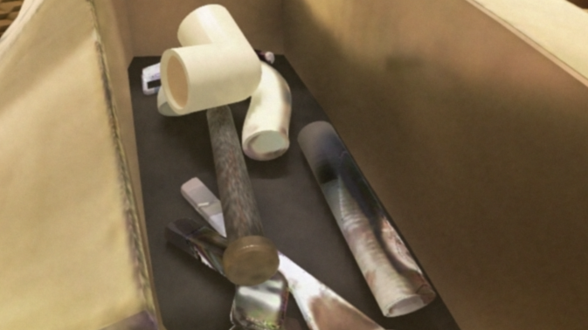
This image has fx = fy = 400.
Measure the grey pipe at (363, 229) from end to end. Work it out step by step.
True size ≈ 11.7 cm
Opposite edges: (301, 129), (414, 311)
Apparent size = √((414 - 301)² + (311 - 129)²) = 214 px
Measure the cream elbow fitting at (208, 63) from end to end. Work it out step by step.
True size ≈ 6.5 cm
Opposite edges: (196, 9), (218, 106)
Apparent size = √((218 - 196)² + (106 - 9)²) = 99 px
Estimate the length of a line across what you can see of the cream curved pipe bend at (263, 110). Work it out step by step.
True size ≈ 2.8 cm
Opposite edges: (248, 109), (290, 112)
Apparent size = √((290 - 248)² + (112 - 109)²) = 42 px
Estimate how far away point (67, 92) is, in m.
0.09
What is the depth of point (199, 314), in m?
0.18
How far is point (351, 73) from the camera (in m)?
0.24
